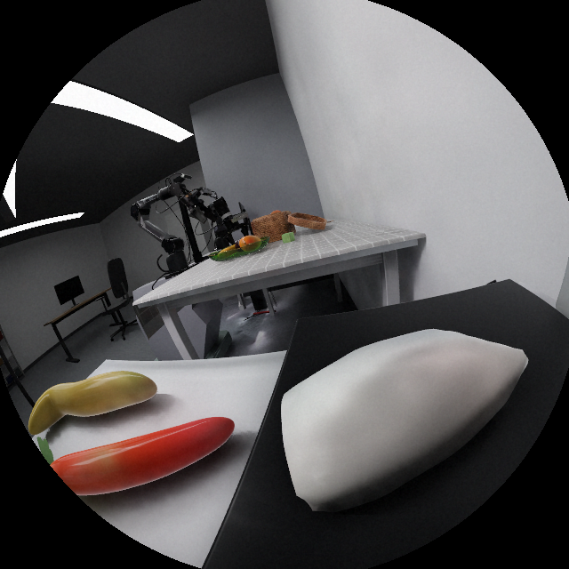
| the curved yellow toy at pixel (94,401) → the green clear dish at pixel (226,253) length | 58.2 centimeters |
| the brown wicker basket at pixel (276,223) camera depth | 86.7 centimeters |
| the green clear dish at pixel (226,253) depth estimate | 64.6 centimeters |
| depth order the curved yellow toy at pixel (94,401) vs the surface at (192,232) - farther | the surface at (192,232) |
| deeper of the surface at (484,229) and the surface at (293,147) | the surface at (293,147) |
